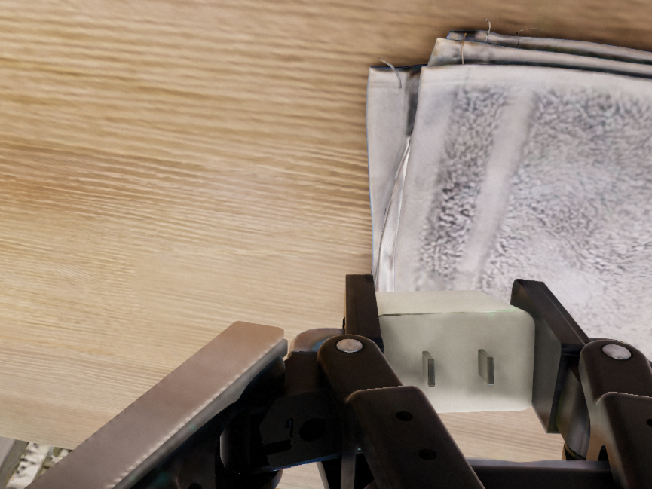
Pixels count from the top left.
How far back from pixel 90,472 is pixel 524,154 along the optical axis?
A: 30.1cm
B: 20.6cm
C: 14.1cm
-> C
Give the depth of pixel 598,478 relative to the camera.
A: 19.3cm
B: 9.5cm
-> B
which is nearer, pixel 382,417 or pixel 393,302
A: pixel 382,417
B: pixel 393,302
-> A
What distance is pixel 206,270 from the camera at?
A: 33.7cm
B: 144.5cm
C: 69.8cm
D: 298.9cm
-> A
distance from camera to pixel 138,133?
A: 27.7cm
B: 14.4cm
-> A
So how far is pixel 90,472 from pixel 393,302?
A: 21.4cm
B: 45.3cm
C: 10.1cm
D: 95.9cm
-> C
